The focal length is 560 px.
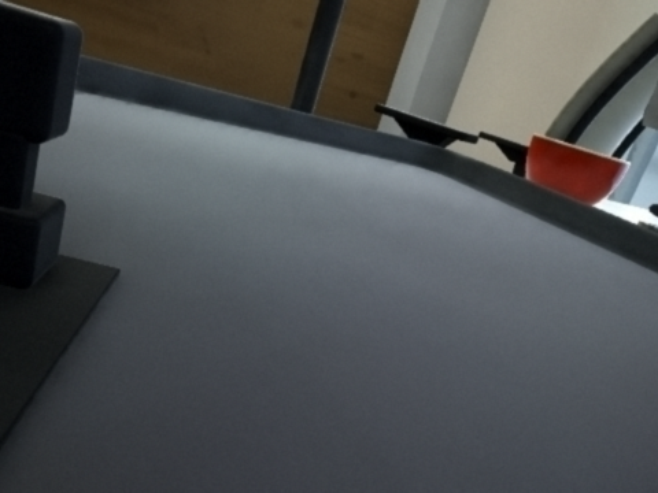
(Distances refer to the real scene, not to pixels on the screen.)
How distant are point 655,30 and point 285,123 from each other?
3.029 ft

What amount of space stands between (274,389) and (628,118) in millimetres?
1373

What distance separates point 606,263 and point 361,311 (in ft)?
0.807

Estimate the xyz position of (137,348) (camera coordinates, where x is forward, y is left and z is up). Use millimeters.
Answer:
(106, 36, -19)

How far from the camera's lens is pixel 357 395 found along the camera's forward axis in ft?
0.377

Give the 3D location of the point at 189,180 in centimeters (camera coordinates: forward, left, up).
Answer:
(23.6, 5.9, 2.8)

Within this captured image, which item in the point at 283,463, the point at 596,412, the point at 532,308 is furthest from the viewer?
the point at 532,308

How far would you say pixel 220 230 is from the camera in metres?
0.186

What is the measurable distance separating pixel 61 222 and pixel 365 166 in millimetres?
329

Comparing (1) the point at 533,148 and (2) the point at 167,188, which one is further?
(1) the point at 533,148

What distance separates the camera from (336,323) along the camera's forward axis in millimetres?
144

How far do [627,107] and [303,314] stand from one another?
1280 millimetres

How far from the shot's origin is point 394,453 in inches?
3.94

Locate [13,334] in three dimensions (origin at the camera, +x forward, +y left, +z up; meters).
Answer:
(0.094, 0.054, -0.015)

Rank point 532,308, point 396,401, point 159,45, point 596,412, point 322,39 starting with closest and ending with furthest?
1. point 396,401
2. point 596,412
3. point 532,308
4. point 322,39
5. point 159,45

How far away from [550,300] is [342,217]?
0.093 m

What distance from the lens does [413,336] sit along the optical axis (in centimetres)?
15.2

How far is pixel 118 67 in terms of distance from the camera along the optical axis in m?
0.378

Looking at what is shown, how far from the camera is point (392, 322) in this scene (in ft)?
0.514

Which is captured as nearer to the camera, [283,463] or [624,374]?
[283,463]

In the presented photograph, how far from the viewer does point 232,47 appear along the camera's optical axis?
1962 mm

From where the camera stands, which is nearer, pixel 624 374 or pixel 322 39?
pixel 624 374

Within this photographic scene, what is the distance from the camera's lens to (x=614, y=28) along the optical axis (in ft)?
5.801
